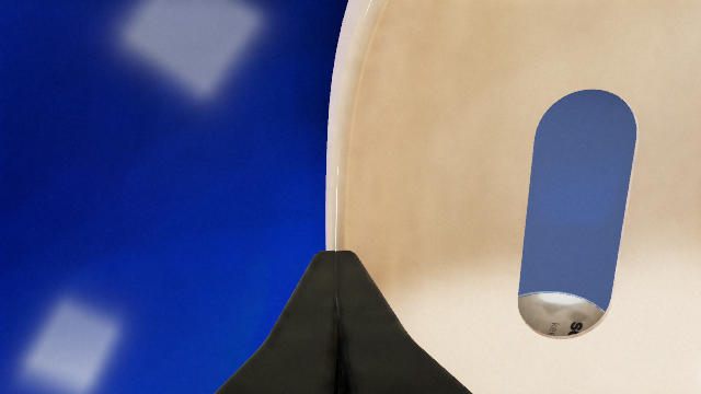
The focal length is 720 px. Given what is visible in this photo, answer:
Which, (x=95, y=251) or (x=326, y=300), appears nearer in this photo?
(x=326, y=300)

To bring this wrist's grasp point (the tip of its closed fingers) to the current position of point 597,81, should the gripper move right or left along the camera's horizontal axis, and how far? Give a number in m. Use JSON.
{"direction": "right", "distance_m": 0.047}

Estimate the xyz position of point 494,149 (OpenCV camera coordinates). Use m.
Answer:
(0.027, -0.009, 0.135)

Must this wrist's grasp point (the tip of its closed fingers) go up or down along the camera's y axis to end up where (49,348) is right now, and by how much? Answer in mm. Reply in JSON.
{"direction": "down", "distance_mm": 28}

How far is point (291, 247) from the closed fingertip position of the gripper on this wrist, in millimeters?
60

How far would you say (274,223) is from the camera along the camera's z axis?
0.17 m

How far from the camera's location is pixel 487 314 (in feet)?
0.48

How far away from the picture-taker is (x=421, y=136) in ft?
0.43

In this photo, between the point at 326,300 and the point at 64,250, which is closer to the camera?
the point at 326,300

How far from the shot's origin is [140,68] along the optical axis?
155 millimetres

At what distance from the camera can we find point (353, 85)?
11.4 cm

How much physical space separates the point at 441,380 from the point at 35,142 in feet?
0.42

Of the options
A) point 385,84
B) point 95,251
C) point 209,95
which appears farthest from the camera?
point 95,251

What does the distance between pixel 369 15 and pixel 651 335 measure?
0.09 m

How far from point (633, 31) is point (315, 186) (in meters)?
0.08

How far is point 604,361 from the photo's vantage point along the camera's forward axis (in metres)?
0.15

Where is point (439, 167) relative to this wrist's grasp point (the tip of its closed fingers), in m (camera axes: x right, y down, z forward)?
(0.019, -0.019, 0.016)

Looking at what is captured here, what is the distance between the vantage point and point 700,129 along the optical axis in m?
0.13

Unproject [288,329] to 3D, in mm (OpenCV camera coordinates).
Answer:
(-7, 16, 84)

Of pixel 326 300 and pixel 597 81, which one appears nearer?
pixel 326 300

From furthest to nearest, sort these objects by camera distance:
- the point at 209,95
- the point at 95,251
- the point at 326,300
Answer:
the point at 95,251, the point at 209,95, the point at 326,300

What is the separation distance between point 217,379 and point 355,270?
11.0cm

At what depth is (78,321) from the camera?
190 mm

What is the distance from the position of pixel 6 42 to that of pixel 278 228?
7.2cm

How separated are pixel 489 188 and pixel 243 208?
62mm

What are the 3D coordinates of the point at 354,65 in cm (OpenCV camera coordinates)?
(0.1, -2.1, 11.2)

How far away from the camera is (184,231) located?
6.89 inches
